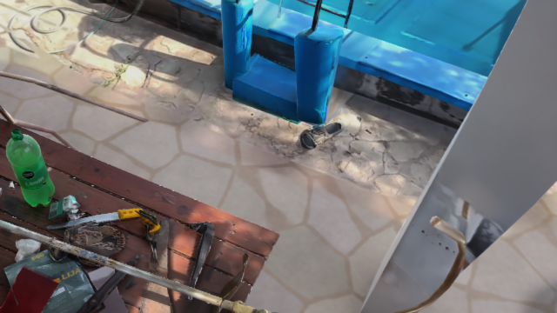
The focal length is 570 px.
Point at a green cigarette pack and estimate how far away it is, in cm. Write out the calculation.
Location: (69, 207)
Edges: (48, 214), (75, 200)
Span in the image = sqrt((75 - 48)^2 + (214 - 200)^2) = 30 px
Actual span: about 9.7 cm
Distance = focal length * actual span / span in the image = 570 * 9.7 / 30 = 184.3 cm
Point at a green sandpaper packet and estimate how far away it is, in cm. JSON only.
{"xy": [63, 296], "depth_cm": 175.4}
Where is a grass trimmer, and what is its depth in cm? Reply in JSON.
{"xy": [141, 274], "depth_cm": 169.0}
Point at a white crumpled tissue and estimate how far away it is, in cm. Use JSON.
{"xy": [24, 251], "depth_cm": 181.0}
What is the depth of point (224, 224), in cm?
198.2
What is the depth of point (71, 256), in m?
1.851
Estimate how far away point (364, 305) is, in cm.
254.9
